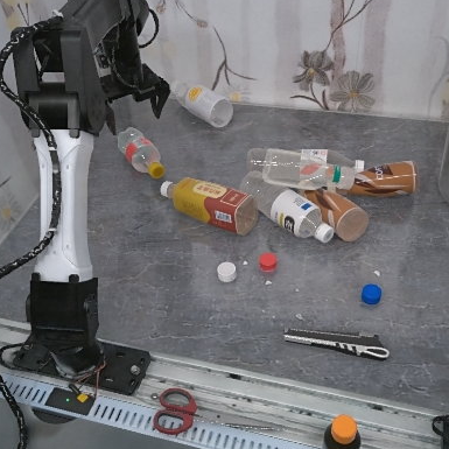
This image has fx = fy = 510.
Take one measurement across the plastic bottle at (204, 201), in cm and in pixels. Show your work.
Physical size ≈ 18.8 cm
Edge pixels: (166, 188), (257, 219)
Size in the image = √((257 − 166)² + (219 − 188)²) = 96 px
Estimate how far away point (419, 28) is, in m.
1.06
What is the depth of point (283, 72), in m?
1.20
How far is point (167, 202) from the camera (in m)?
1.01
